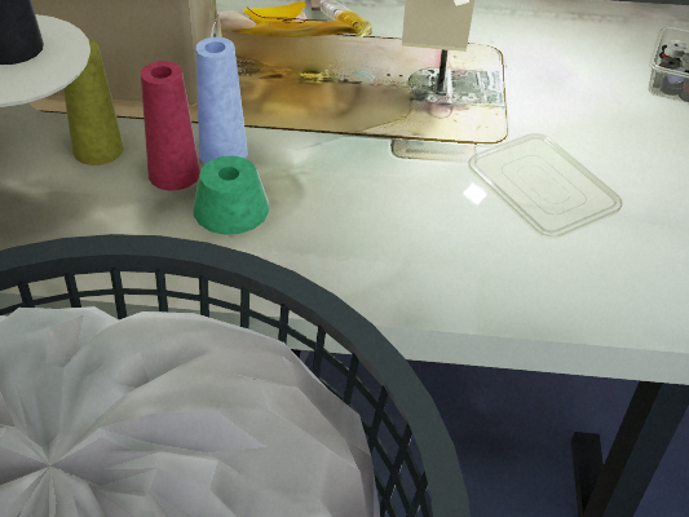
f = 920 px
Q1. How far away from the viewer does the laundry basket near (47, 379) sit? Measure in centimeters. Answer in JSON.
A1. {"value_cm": 48.1}

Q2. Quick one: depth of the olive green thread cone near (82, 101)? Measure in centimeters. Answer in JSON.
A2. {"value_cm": 80.3}

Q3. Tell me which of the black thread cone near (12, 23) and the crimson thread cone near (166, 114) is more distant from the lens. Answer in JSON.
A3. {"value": "crimson thread cone"}

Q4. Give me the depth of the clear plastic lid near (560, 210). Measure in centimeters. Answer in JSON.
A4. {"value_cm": 82.1}

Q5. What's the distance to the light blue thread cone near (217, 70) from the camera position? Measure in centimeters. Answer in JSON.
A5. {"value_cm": 78.3}

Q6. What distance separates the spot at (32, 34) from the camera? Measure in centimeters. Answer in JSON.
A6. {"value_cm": 64.4}

